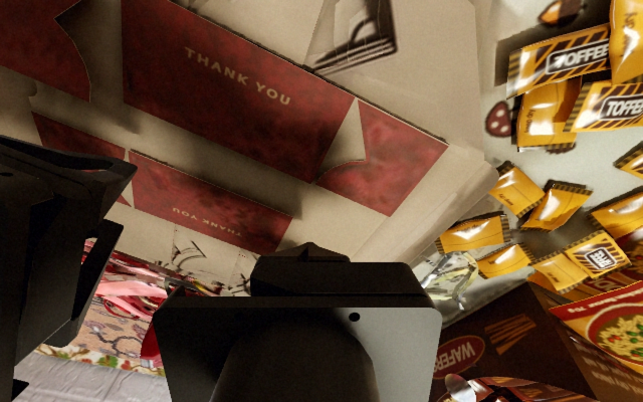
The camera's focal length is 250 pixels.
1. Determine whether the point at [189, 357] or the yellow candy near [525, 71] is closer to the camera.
point at [189, 357]
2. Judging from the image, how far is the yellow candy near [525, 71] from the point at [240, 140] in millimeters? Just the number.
173
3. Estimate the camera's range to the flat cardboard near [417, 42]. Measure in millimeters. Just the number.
133
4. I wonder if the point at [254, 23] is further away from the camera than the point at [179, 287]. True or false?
True.
